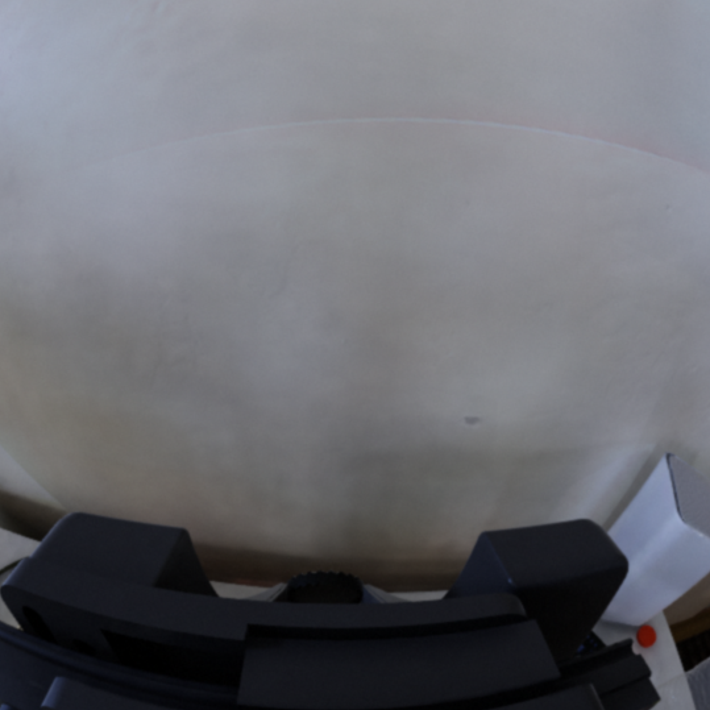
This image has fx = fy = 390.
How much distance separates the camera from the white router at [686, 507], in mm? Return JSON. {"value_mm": 253}
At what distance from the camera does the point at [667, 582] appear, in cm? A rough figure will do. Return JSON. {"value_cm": 27}
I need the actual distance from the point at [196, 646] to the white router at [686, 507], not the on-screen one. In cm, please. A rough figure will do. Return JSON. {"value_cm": 41}
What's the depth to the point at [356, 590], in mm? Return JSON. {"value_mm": 130}
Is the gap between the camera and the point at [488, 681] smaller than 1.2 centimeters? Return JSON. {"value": false}
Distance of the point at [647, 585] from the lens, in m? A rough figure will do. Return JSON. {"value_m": 0.28}
